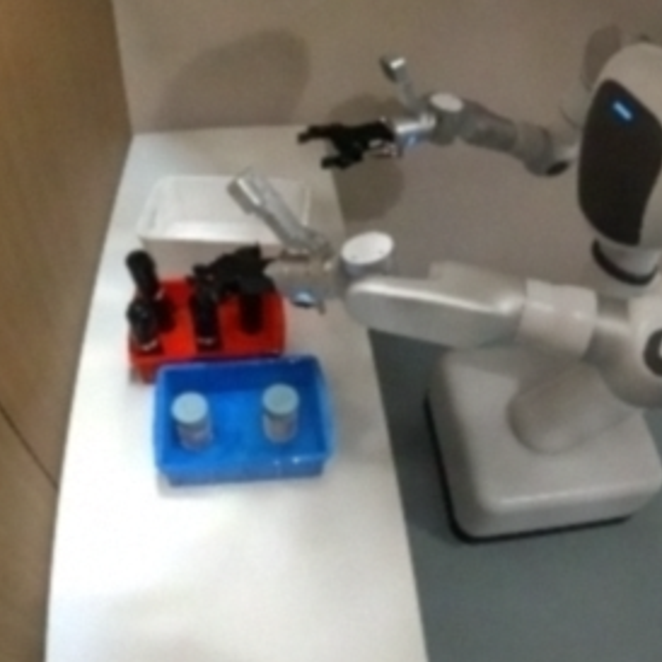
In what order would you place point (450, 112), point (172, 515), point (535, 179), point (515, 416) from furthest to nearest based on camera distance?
point (535, 179) → point (515, 416) → point (450, 112) → point (172, 515)

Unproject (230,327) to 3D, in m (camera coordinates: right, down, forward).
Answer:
(-0.173, -0.007, 0.978)

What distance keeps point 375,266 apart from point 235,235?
1.954 feet

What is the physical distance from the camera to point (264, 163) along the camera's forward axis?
1344 millimetres

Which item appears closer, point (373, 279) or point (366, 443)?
point (373, 279)

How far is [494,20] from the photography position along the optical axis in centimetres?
129.2

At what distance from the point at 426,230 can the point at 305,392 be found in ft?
3.521

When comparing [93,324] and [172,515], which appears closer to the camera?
[172,515]

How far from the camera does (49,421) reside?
0.751m

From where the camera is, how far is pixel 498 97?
1.470m

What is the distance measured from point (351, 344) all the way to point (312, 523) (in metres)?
0.333

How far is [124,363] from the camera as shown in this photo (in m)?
0.915

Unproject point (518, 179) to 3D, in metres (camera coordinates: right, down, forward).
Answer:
(0.586, -0.482, 1.694)

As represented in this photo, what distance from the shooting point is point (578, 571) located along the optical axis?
1.367m

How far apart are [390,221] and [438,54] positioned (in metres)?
0.569

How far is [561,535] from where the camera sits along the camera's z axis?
1438 mm

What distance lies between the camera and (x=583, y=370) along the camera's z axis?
1.264m

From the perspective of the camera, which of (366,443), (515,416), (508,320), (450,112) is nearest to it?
(508,320)

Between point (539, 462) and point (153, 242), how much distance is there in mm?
985

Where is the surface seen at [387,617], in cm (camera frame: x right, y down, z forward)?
(7.8, 36.9, 67.4)

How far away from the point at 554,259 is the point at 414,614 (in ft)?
5.268

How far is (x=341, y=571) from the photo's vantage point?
0.713 m

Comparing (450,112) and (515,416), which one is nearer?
(450,112)
